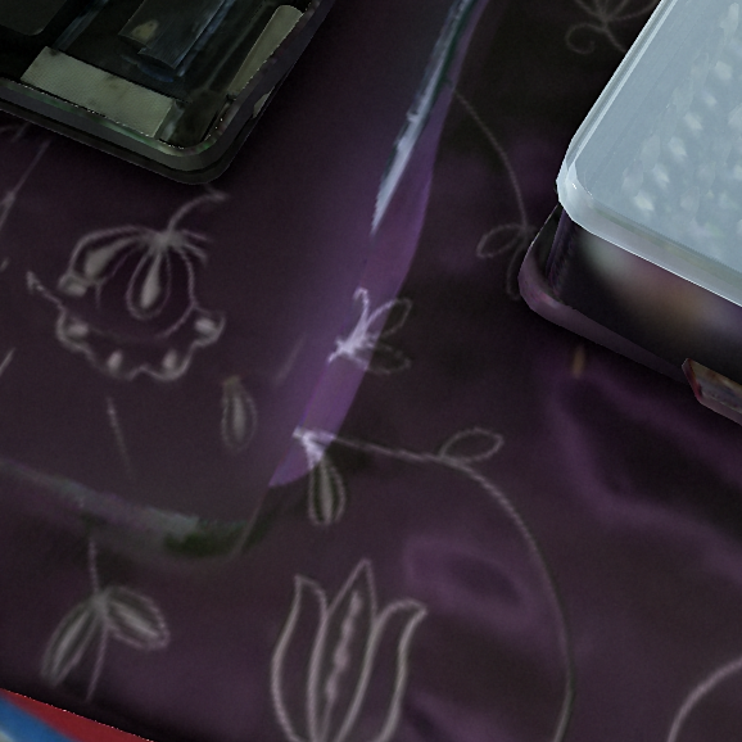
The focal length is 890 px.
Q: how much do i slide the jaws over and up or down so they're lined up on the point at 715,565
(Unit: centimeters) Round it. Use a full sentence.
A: The in-plane displacement between the gripper axis and the point at 715,565 amounts to 6cm right and 8cm down.
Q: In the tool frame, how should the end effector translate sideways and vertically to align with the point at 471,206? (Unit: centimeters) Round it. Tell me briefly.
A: Move the gripper 2cm right and 2cm down.
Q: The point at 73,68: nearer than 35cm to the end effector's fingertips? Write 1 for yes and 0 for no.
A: 1
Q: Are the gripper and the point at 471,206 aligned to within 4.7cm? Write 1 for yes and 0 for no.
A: 1
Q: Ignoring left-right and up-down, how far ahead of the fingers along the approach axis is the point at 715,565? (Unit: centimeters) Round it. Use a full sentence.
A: In the pointing direction, the distance still to close between the jaws and the point at 715,565 is 6cm.
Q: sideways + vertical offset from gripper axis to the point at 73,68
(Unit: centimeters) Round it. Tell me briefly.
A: Go 8cm left and 1cm up.
